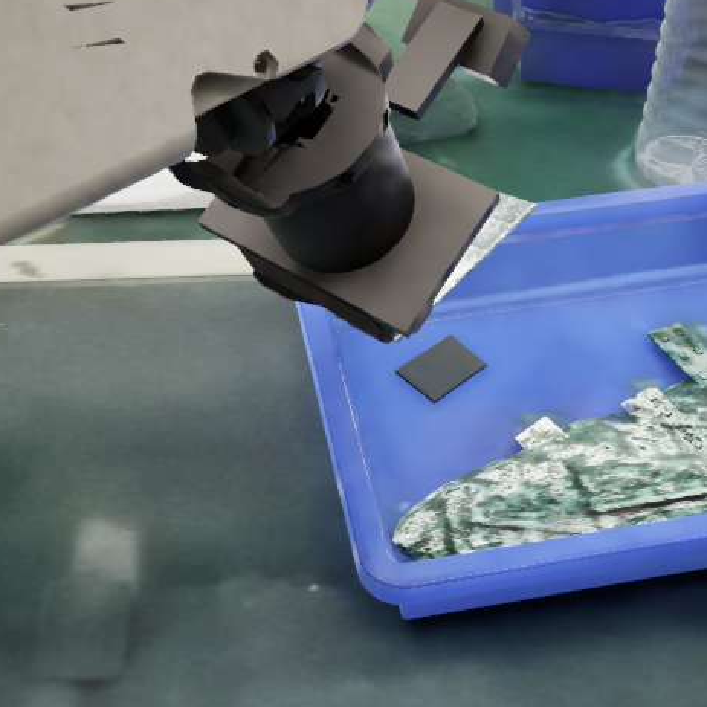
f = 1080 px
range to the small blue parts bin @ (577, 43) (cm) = 82
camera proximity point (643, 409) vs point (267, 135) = point (267, 135)
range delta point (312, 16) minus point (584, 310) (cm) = -39
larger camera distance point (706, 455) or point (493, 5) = point (493, 5)
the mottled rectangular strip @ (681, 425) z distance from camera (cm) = 57
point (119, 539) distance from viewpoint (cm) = 55
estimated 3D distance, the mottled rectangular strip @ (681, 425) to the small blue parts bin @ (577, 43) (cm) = 37
